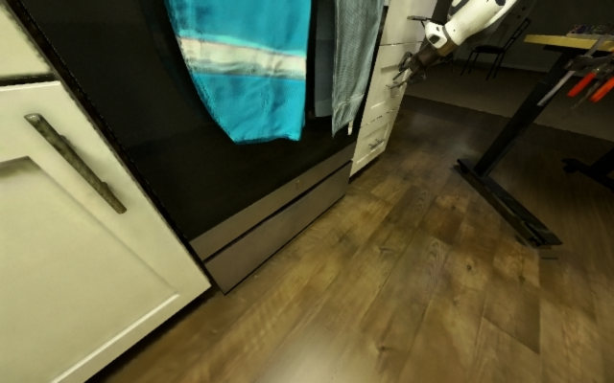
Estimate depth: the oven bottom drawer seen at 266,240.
69.8 cm

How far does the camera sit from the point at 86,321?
38.2 cm

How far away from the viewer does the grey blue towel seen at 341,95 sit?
46.9 cm

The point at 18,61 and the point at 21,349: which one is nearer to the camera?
the point at 18,61

